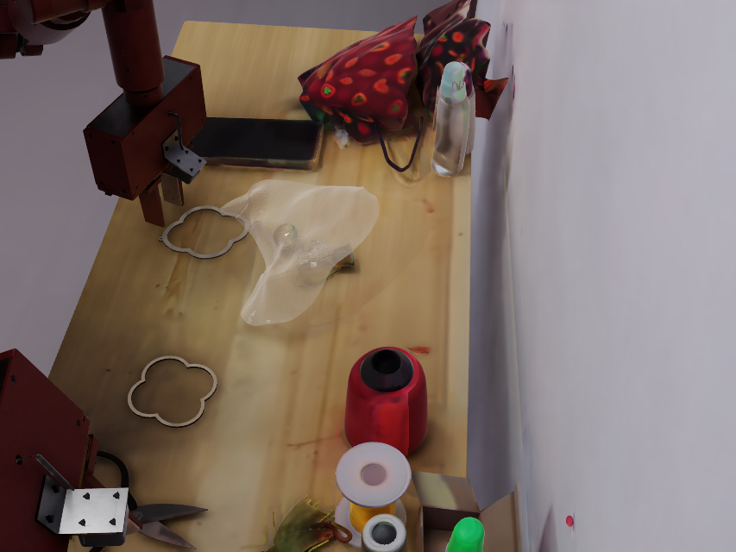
<question>What's the depth to the green tassel seen at (288, 539) in cm? Format: JSON</question>
<answer>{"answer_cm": 76.4}</answer>
<question>By what amount is the clear bottle seen at (454, 141) deeper than the spot at (383, 486) in cm? Format: JSON</question>
<answer>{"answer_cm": 33.4}</answer>
<question>Tell me whether the red patterned cloth seen at (357, 90) is closer to the camera than the spot at (159, 57). Format: JSON</question>
<answer>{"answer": false}</answer>
<question>Need depth of the translucent plastic bag seen at (274, 216) from the camera. I need it in cm. Format: JSON</question>
<answer>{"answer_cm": 98.3}</answer>
<question>For this image, determine the depth of the spot at (141, 363). I need it in cm. Format: JSON</question>
<answer>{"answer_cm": 89.8}</answer>
<question>I want to know how far the spot at (379, 80) is from the camera. I need it in cm. Format: JSON</question>
<answer>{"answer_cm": 111.8}</answer>
<question>Given the spot at (334, 550) and the spot at (178, 306), return the one farther from the camera. Format: JSON</question>
<answer>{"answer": "spot at (178, 306)"}</answer>
